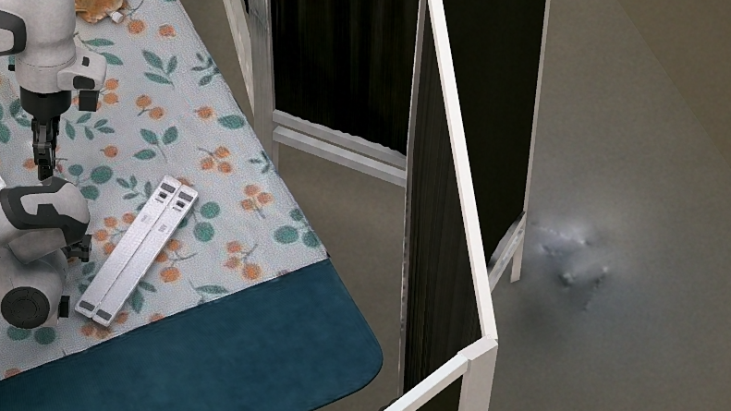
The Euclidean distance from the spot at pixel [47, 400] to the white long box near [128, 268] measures 24 cm.
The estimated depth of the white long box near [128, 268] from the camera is 440 cm.
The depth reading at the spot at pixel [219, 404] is 431 cm.
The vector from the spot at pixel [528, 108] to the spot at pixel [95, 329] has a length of 83 cm.
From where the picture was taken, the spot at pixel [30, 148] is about 452 cm away.
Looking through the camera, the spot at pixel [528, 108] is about 472 cm away.
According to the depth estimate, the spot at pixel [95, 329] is 437 cm from the camera.
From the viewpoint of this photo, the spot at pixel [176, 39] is 462 cm away.
